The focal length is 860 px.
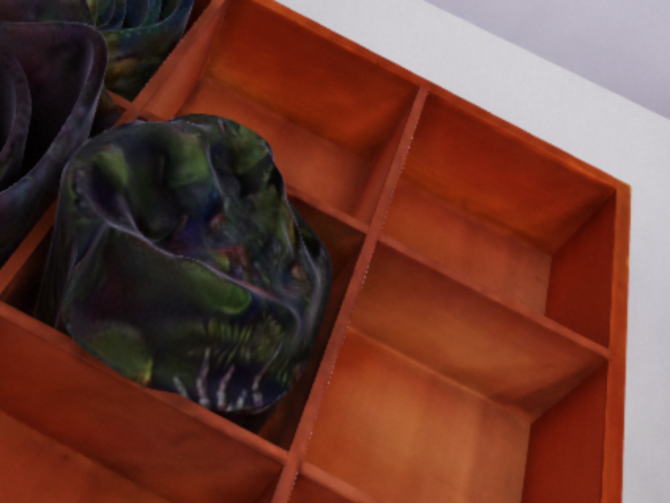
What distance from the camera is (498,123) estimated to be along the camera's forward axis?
0.332 metres

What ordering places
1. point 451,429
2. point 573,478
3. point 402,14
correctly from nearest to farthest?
1. point 573,478
2. point 451,429
3. point 402,14

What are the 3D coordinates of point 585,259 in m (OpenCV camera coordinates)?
(0.094, 0.002, 0.332)

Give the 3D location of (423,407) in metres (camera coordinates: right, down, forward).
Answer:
(0.029, 0.052, 0.295)

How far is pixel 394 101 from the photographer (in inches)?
13.22

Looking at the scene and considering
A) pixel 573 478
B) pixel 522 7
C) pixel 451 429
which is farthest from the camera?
pixel 522 7

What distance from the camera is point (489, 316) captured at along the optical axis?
279mm

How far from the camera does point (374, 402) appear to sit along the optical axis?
0.947 feet

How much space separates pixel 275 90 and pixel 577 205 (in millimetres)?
129

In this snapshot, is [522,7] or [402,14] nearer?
[402,14]

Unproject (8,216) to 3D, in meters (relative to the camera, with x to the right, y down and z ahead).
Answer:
(-0.080, -0.008, 0.207)

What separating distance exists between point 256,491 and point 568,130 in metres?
0.285

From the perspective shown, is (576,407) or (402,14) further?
(402,14)

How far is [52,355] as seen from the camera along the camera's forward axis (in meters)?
0.209

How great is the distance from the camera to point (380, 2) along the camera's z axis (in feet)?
1.470

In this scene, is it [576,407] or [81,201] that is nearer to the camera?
[81,201]

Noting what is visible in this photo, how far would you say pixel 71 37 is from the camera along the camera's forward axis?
0.243 metres

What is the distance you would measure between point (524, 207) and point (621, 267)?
2.24 inches

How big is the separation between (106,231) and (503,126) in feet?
0.600

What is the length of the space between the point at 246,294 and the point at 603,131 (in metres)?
0.300

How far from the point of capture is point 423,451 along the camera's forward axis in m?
0.285

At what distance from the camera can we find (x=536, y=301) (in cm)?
34.8
